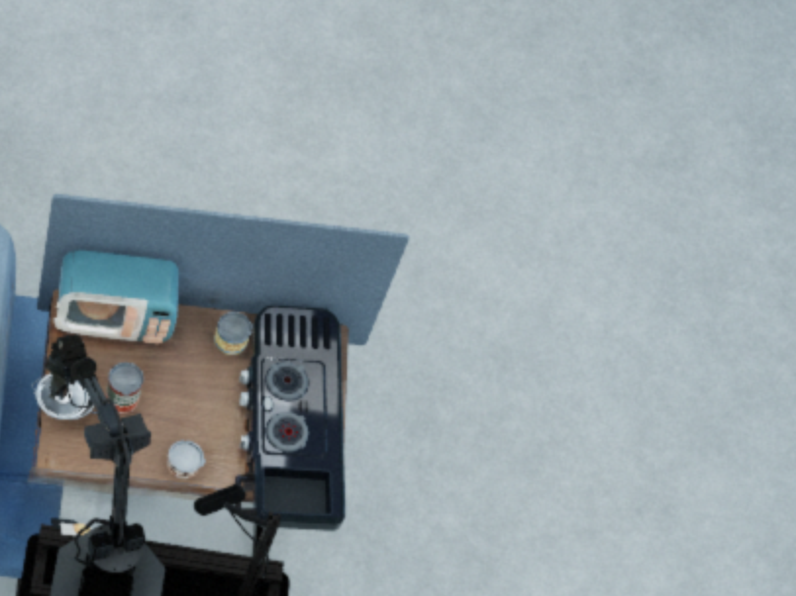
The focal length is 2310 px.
Compute the depth of the dark toy stove located at x=308, y=473 in camera coordinates.
A: 14.3 feet B: 23.3 feet
A
What's the teal toy microwave located at x=104, y=302's width?
A: 1.3 feet B: 0.7 feet C: 2.2 feet
B
How far is the teal toy microwave located at x=104, y=302 from where the picture was taken?
A: 14.2 feet B: 3.4 feet C: 5.5 feet D: 8.9 feet
A
